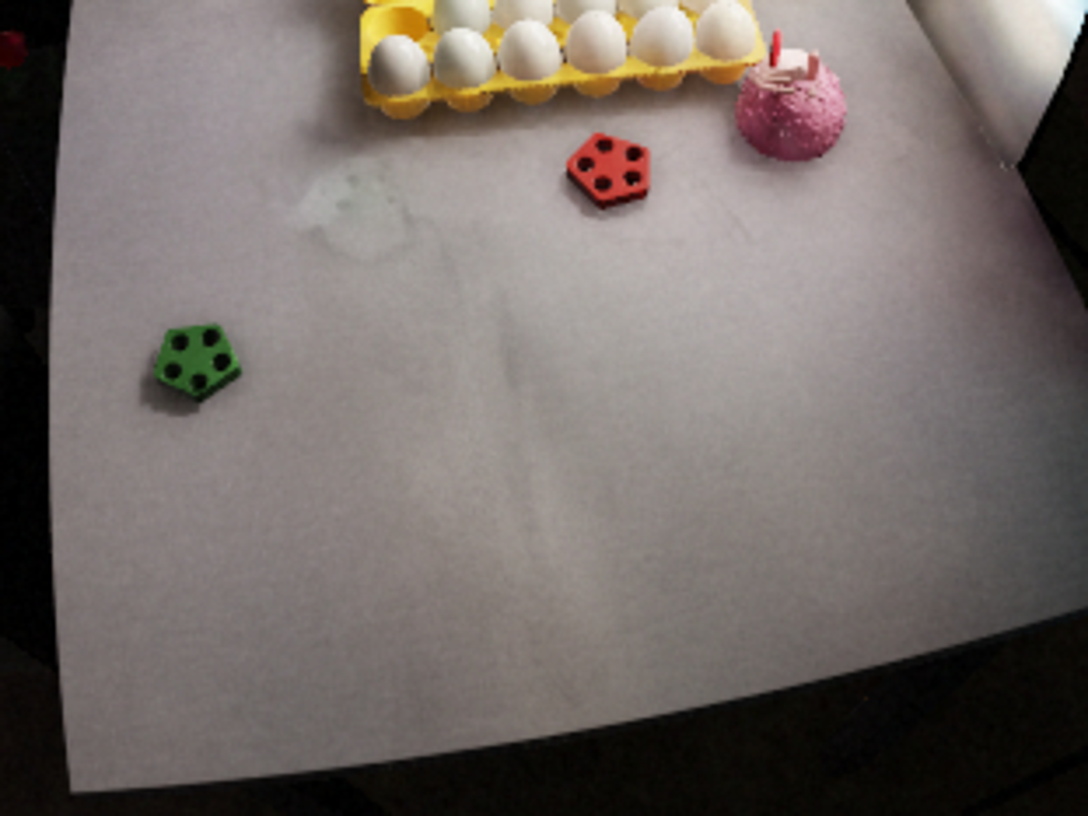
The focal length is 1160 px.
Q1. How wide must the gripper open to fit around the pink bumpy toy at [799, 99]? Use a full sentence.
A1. From the image, the width of the pink bumpy toy at [799, 99] is estimated at 7.3 cm.

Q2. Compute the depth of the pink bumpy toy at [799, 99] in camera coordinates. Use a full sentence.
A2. The distance between the lens and the pink bumpy toy at [799, 99] is 72.5 cm.

